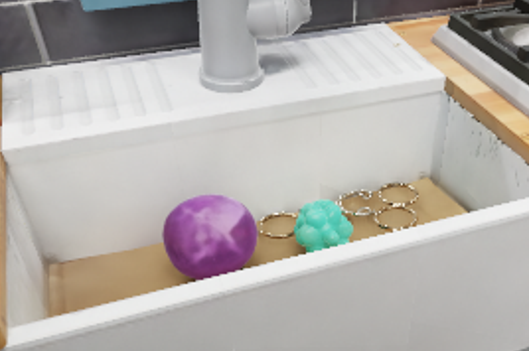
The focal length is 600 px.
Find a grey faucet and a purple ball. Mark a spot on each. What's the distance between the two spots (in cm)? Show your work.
Grey faucet: at (226, 54), depth ≈ 42.9 cm
Purple ball: at (190, 235), depth ≈ 40.2 cm
Offset across the image ≈ 13.3 cm
Depth offset = 42.9 − 40.2 = 2.7 cm
Distance = √(offset across the image² + depth offset²) = √(13.3² + 2.7²) = 13.6 cm
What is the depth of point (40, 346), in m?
0.29
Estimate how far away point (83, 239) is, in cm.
44.8
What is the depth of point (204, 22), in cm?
42.0
